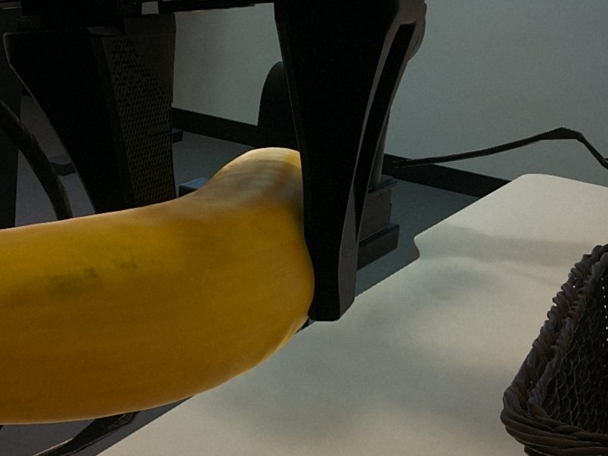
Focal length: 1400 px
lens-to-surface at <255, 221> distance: 29 cm
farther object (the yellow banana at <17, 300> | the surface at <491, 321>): the surface at <491, 321>
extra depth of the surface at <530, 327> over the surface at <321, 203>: 64 cm
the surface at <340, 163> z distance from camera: 30 cm
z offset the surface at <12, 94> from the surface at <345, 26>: 57 cm
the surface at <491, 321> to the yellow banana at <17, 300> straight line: 72 cm
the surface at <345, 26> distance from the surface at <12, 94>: 60 cm
